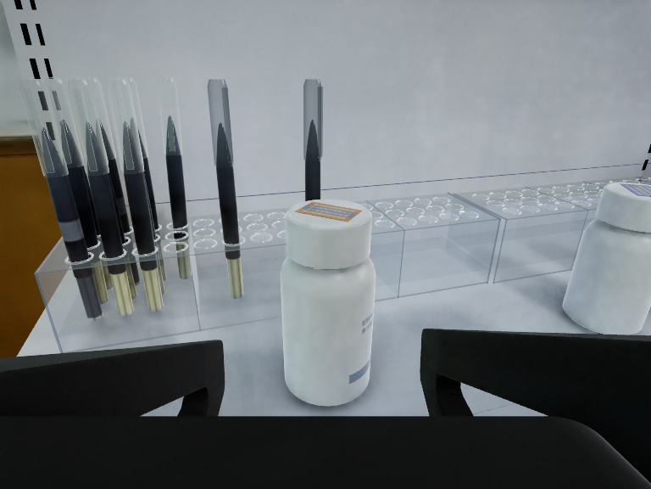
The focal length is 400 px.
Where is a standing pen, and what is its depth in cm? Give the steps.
Position in the image: (68, 205)
Edge pixels: (57, 177), (80, 261)
Apparent size = √((80 - 57)² + (261 - 177)²) = 87 px
True size ≈ 4.8 cm
Depth = focal length · true size / apparent size = 400 · 4.8 / 87 = 22.1 cm
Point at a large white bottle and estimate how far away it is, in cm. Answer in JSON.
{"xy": [325, 278], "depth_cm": 17.0}
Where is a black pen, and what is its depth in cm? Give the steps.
Position in the image: (147, 244)
Edge pixels: (133, 174), (147, 253)
Apparent size = √((147 - 133)² + (253 - 174)²) = 80 px
True size ≈ 4.7 cm
Depth = focal length · true size / apparent size = 400 · 4.7 / 80 = 23.5 cm
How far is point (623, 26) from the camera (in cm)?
45.0
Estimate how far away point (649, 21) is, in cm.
45.8
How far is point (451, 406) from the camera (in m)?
0.09
